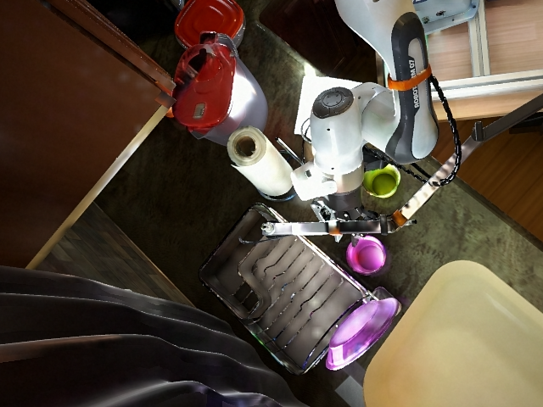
[request] From the camera, how far is the purple bowl at (348, 331), in centimeters? No need to be exact. Just the number.
[reply] 106
[request] Distance of the paper towel roll at (263, 170) from the lens, in centimeters? No need to be exact. Just the number.
[reply] 115
[request] What is the range offset of the point at (484, 154) behind the purple cup at (362, 263), in centimeters? No need to be exact. Just the number.
[reply] 84
[request] When you look at this picture and think about how far things are from the camera, which would you say is nearer, the point at (323, 219) or the point at (408, 90)?
[reply] point at (408, 90)
